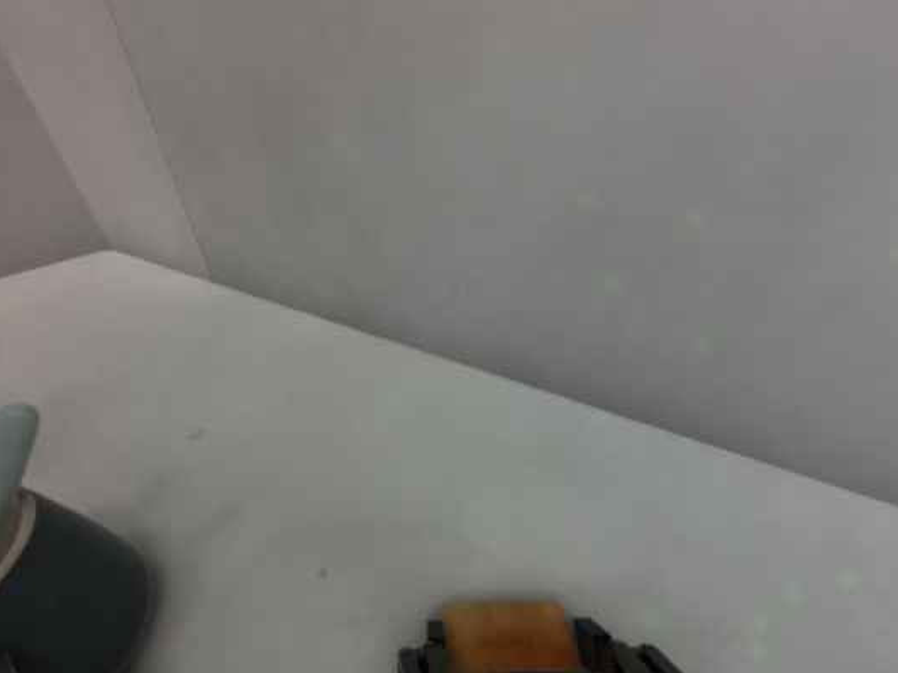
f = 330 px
How long is a straight line from the fingertips to the spot at column 326, row 214? Use meters. -> 0.357
Is my end effector aligned on the spot at column 432, row 492 inside 0.03 m? (Y/N) -> N.
Horizontal alignment with the spot at column 161, row 490 requires moving which way, left or right? -> left
Determine the axial distance between the fingertips and the spot at column 432, row 492. Use meters. -> 0.053
how far do I still have to push forward to be even with the spot at column 161, row 490
Use meters. -> 0.041
According to the camera on the gripper, do we move up or down to point at the spot at column 161, row 490? -> up
